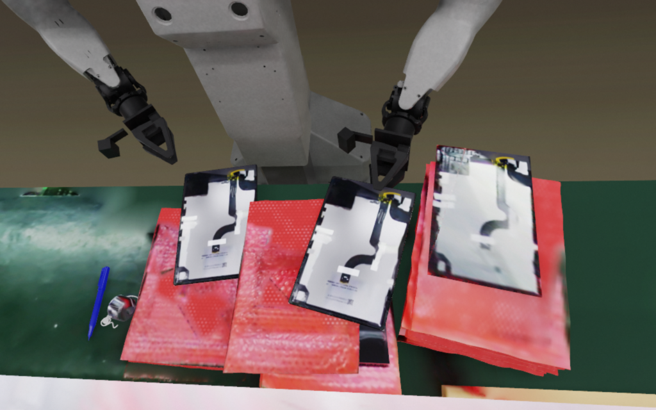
The estimated depth of the red bubble sleeve at [279, 336] from the camera is 61.7 cm.
Of the blue marker pen at [105, 270] and the display panel at [346, 247], the more remote from the camera is the blue marker pen.
In the depth comparison of the point at [236, 179] and the point at [366, 207], the closer one is the point at [366, 207].
From the look of it, the silver metal cylinder at [123, 312] is 72.2 cm from the camera.
Along the camera's viewing axis, the point at [52, 12] is 79.8 cm out.
Depth-wise, the point at [450, 4] exceeds the point at [470, 275] by 11.2 cm.
The camera depth at the point at [629, 401] is 59.5 cm.
